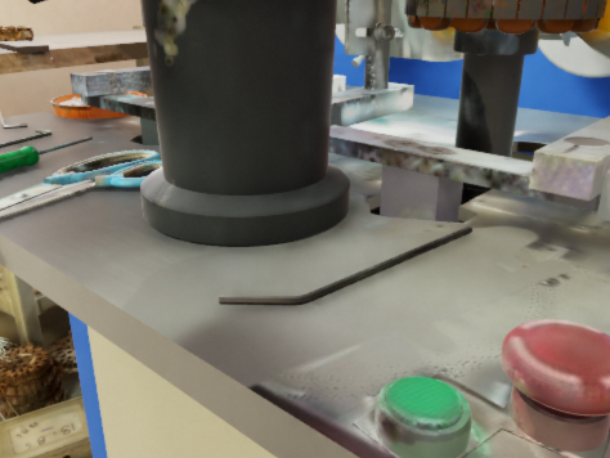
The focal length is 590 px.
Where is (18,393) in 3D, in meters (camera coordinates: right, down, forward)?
(-0.658, 0.377, 1.349)

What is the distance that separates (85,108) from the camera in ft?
2.036

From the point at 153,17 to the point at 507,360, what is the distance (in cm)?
23.4

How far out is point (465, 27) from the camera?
14.28 inches

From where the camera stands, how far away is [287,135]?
30.9 centimetres

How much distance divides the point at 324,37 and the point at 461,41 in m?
0.141

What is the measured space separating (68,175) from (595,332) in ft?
1.143

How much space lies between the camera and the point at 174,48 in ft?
0.959

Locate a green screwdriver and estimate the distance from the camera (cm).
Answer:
(19, 157), 44.6 cm

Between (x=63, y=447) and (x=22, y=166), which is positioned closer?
(x=22, y=166)

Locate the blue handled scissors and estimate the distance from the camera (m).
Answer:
(67,179), 0.408 m

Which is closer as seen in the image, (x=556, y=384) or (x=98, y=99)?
(x=556, y=384)

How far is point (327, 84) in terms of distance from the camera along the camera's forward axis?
0.322 metres

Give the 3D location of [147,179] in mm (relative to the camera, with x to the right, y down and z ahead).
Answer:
(-96, -30, 355)

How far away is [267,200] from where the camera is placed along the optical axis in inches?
12.34

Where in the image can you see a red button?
[557,360]

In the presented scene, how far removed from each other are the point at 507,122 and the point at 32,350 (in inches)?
53.02

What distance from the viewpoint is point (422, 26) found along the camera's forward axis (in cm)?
38.7

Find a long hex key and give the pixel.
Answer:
[322,292]

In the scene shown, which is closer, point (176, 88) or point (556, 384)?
point (556, 384)

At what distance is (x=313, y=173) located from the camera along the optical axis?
1.086ft
